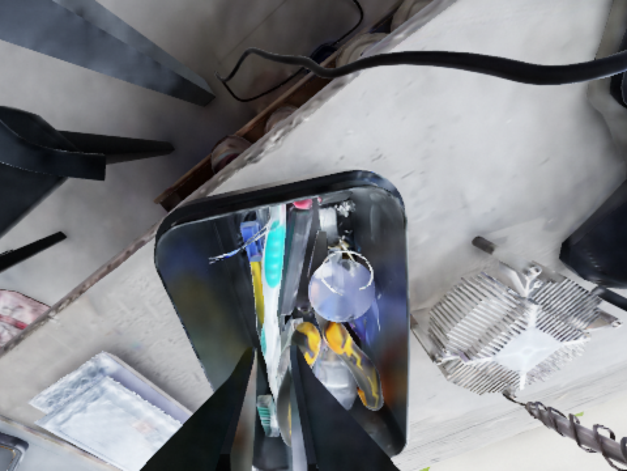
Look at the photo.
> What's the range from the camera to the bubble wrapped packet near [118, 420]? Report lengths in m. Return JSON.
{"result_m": 0.170}
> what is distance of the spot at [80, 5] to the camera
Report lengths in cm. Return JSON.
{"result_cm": 16.8}
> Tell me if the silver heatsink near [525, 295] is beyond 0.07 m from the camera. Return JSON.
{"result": true}
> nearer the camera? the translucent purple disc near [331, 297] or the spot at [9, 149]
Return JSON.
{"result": "translucent purple disc near [331, 297]"}
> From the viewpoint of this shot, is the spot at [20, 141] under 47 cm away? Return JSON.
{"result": true}
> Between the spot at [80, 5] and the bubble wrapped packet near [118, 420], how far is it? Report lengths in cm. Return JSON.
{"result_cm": 32.8}
